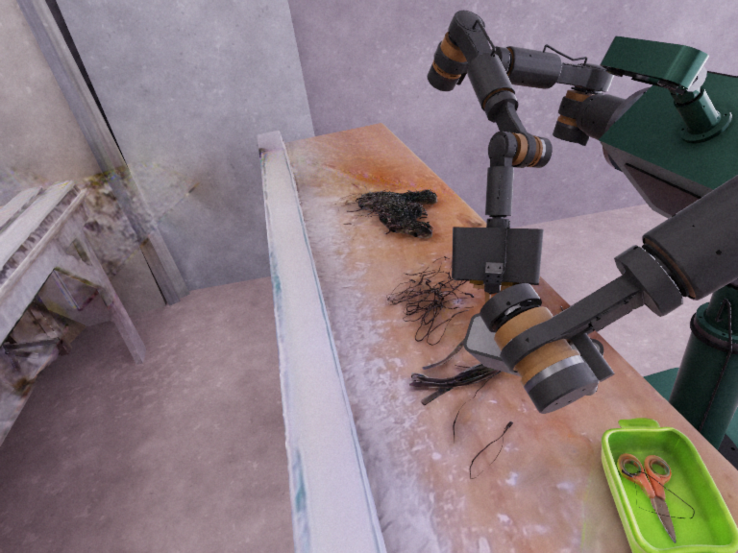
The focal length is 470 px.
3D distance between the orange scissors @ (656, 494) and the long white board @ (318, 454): 17.8 inches
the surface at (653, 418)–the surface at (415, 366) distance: 15.1 inches
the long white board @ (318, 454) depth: 26.6 inches
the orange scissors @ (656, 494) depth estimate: 23.7 inches
